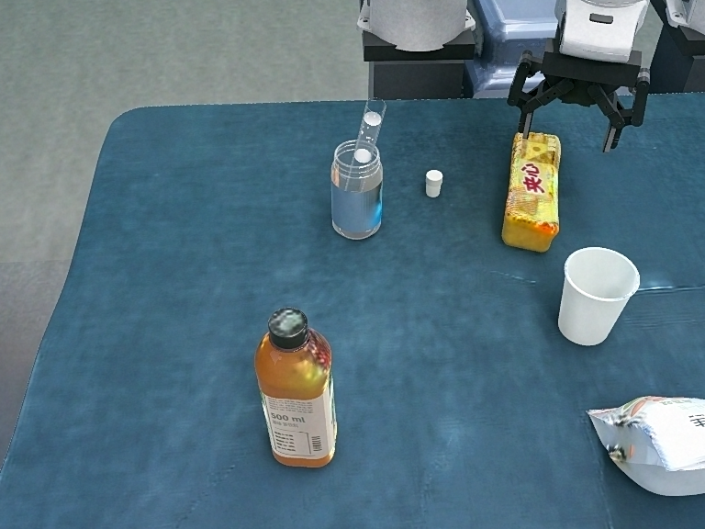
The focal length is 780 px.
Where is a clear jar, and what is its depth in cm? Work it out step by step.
Pixel: (354, 186)
Edges: (331, 189), (381, 189)
Size in pixels = 381 - 331 = 50 px
Real size ≈ 5.7 cm
Distance = focal length · real size / size in pixels = 780 · 5.7 / 50 = 88.9 cm
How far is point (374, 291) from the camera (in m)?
0.883
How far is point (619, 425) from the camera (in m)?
0.717
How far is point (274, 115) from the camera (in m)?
1.115
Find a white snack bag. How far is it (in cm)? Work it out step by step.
Pixel: (643, 428)
Edges: (645, 396), (645, 488)
Size in pixels = 488 - 396 = 92 px
Real size ≈ 8.1 cm
Distance = focal length · real size / size in pixels = 780 · 8.1 / 92 = 68.7 cm
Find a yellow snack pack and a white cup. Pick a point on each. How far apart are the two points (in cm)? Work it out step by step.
Yellow snack pack: at (526, 183), depth ≈ 93.1 cm
White cup: at (581, 320), depth ≈ 80.2 cm
Gap in the image plane ≈ 15.7 cm
Depth gap = 93.1 - 80.2 = 12.9 cm
Total distance = √(gap in the image plane² + depth gap²) = √(15.7² + 12.9²) = 20.3 cm
